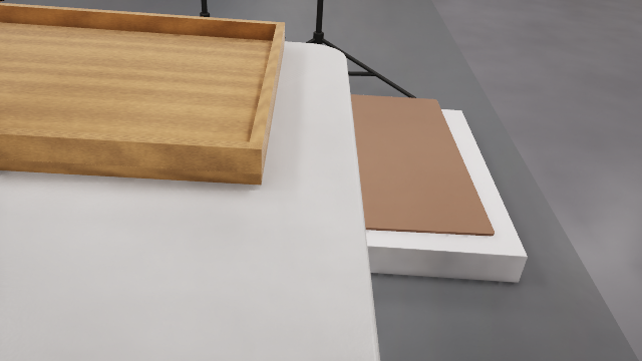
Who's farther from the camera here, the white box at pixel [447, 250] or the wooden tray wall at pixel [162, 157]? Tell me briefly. The white box is further.
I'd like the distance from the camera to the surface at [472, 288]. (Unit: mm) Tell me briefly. Roughly 1377mm from the viewpoint.
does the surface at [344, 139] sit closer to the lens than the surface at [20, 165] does Nope.
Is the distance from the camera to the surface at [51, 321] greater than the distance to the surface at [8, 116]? Nope.
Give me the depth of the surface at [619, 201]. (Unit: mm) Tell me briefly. The surface at [619, 201] sits about 1776mm away.
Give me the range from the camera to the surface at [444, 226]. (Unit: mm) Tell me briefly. It's roughly 1424mm from the lens.
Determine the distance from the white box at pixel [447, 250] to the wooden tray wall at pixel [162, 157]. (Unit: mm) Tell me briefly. It comes to 1145mm.
